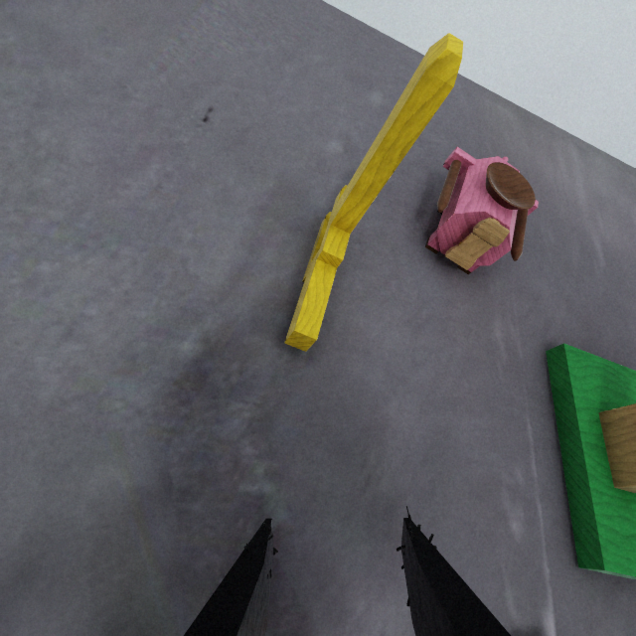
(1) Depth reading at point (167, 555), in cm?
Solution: 15.1 cm from the camera.
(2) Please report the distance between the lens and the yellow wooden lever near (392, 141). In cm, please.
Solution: It's roughly 16.5 cm from the lens.
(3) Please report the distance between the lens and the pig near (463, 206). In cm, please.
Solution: Estimated at 24.9 cm.
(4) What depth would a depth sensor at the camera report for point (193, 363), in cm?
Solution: Point (193, 363) sits about 18.6 cm away.
